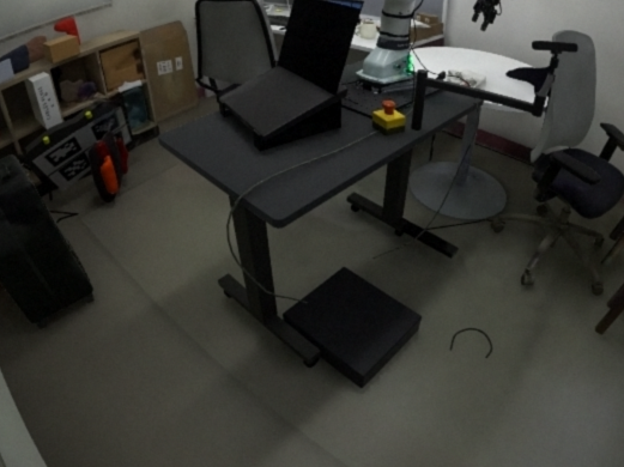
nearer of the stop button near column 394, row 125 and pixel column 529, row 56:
The stop button near column 394, row 125
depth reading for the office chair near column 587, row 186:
1.52 m
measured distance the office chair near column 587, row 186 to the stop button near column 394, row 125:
1.06 m
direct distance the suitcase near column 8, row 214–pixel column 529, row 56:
2.93 m
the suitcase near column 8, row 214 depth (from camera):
1.30 m
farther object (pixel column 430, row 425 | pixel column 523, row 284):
Pixel column 523, row 284
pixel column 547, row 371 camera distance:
1.38 m
